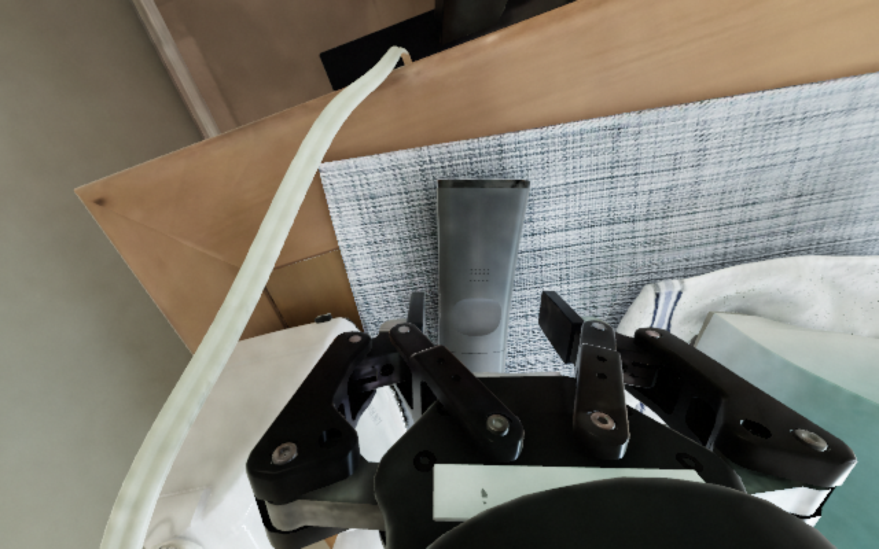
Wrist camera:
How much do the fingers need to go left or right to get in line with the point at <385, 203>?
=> 2 in to the left.
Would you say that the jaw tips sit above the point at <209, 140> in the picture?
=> No.
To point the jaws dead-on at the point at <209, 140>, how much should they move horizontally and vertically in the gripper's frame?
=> 6 in to the left; 3 in up.
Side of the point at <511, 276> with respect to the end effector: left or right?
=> Right.
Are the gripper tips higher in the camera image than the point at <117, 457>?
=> Yes.
